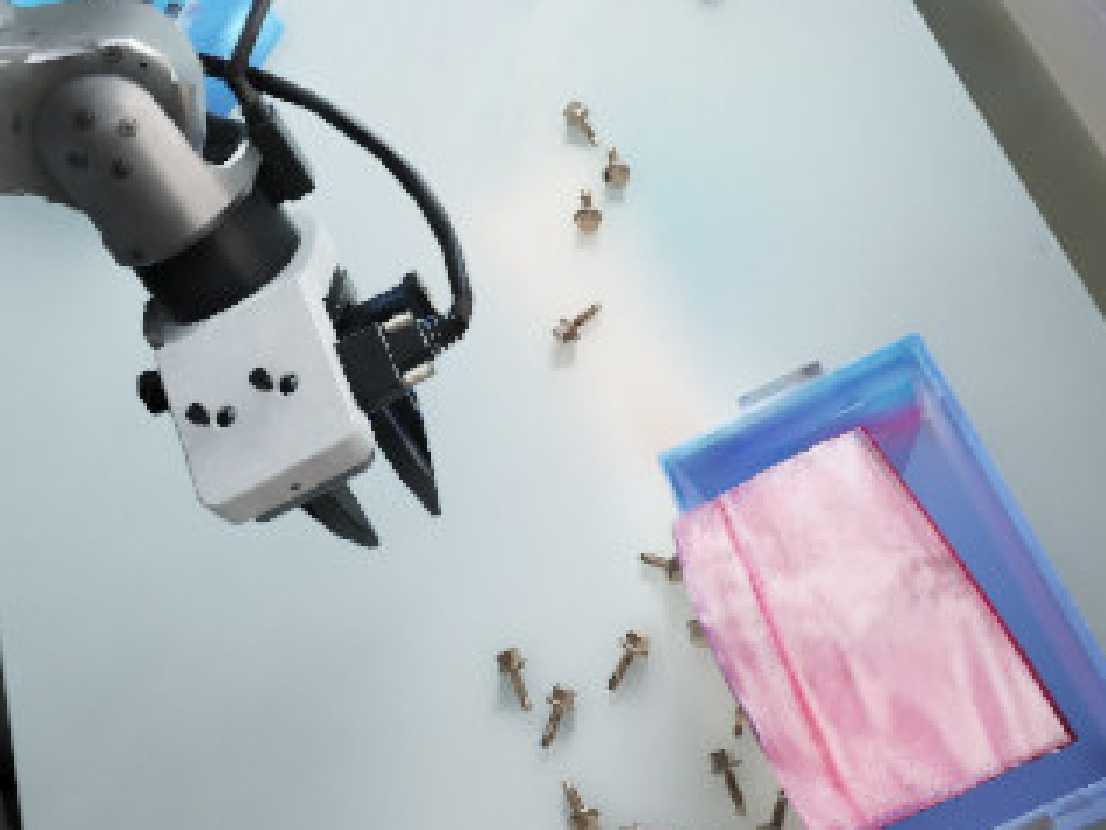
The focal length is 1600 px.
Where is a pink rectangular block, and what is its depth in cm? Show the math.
Pixel: (827, 558)
Edge pixels: (772, 466), (948, 799)
Apparent span = √((948 - 772)² + (799 - 466)²) = 377 px
True span ≈ 10.6 cm
Depth = focal length · true span / apparent span = 1600 · 10.6 / 377 = 45.0 cm
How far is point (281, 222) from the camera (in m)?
0.485
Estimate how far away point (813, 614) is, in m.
0.458
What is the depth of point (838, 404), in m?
0.509
